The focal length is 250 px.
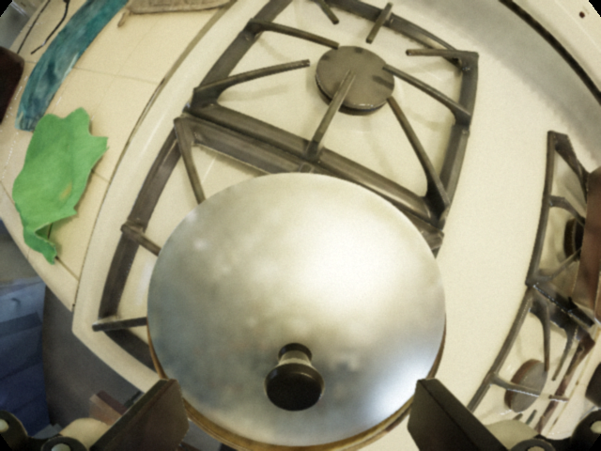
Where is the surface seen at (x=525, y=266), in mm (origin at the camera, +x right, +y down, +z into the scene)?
(254, 46, 202)

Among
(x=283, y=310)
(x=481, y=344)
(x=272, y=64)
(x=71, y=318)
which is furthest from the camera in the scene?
(x=71, y=318)

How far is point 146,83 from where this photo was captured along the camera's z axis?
0.665 feet

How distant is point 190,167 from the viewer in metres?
0.173

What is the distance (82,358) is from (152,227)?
1.837 meters

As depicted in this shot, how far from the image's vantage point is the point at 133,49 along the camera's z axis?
20.6 centimetres

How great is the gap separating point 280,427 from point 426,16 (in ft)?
1.424

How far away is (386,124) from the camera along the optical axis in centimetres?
23.7

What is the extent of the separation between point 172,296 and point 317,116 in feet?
0.697

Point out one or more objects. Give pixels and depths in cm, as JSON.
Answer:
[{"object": "burner grate", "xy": [533, 306], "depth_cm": 18.7}, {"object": "blue towel", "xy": [40, 107], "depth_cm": 19.8}, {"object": "green towel", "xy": [47, 196], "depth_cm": 16.6}]

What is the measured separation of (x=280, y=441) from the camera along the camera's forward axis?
4.19 inches

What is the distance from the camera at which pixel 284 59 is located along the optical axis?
244mm

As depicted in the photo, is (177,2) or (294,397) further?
(177,2)

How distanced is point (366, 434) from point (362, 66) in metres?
0.303

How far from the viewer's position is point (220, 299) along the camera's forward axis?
3.84 inches

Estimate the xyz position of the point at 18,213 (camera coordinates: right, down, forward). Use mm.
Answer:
(-408, -17, 197)

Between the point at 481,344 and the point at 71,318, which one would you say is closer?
the point at 481,344

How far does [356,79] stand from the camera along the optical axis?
21.1cm
